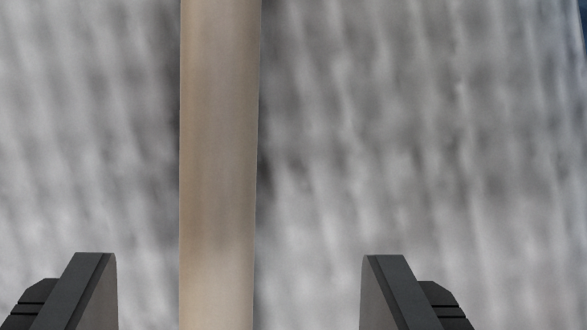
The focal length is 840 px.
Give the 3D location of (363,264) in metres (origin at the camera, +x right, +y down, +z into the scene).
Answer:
(0.013, 0.018, 0.154)

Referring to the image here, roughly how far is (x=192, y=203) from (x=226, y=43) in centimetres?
3.2

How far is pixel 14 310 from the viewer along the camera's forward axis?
13.3 centimetres

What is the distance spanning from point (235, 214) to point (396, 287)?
1.59 inches

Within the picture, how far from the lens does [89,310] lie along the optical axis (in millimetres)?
129

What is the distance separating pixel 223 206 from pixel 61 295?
4.2 cm

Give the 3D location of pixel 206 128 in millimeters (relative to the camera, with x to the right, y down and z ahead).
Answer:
(-16, -7, 159)

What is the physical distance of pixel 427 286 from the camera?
14.8 centimetres

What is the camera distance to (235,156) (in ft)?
0.530

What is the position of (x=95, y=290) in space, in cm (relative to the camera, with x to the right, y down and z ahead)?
(-3.2, 2.0, 13.3)

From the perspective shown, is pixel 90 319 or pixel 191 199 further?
pixel 191 199

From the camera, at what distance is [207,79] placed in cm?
15.7

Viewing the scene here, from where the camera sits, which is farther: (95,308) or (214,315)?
(214,315)

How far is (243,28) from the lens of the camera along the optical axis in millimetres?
156

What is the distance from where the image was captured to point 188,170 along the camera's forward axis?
16.3 centimetres

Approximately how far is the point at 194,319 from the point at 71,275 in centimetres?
3.8

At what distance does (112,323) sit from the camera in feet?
0.492

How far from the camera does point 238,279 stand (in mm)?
168

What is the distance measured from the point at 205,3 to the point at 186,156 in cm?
3.0

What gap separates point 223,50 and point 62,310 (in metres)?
0.057
